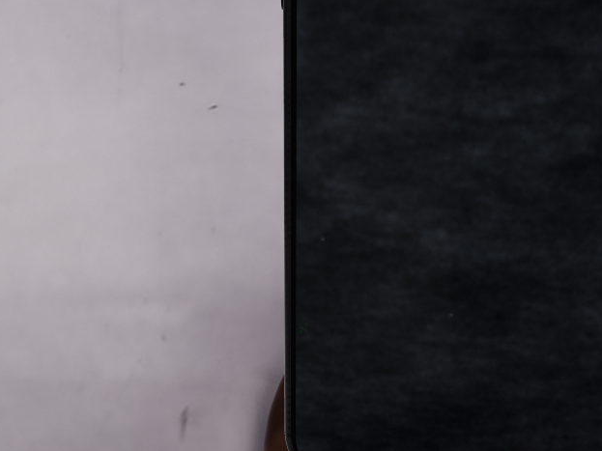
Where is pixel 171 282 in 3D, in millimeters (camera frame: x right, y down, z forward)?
(-35, 15, 258)

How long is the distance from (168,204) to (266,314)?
0.045 metres

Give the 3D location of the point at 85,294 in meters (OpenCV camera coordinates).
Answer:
(-0.058, 0.018, 0.258)

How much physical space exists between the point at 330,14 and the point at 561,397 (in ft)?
0.233

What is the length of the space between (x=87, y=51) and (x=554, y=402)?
20.2 cm

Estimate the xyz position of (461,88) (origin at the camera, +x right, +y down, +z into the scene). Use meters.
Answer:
(0.022, -0.019, 0.131)

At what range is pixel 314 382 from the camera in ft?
0.507

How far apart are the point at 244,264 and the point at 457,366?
0.116 m

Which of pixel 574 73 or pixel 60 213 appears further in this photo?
pixel 60 213

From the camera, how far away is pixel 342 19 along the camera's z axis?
129mm

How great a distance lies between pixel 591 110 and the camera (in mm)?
131

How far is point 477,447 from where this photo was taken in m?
0.158

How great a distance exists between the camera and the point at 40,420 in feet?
0.787

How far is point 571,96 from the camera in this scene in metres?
0.131

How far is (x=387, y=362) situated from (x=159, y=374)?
10.6cm

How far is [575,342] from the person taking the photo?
0.147 m

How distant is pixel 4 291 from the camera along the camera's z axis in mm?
260

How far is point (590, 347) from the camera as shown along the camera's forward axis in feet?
0.484

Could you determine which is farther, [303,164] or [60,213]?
[60,213]

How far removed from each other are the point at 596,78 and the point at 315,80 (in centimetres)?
3.8
